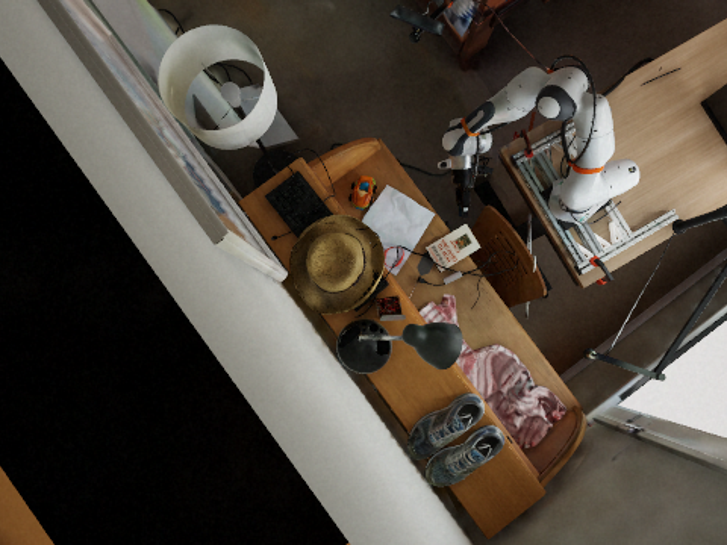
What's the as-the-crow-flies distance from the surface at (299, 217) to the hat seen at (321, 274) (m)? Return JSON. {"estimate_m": 0.22}
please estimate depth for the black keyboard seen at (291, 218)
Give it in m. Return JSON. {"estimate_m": 2.01}
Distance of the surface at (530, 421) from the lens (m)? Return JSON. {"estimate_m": 2.34}
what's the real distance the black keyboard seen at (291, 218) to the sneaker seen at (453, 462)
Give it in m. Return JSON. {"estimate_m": 0.86}
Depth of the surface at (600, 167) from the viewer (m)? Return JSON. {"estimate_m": 2.00}
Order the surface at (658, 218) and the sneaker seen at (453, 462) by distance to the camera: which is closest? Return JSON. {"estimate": "sneaker seen at (453, 462)"}
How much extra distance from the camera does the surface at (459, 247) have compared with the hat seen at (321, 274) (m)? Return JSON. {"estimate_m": 0.54}
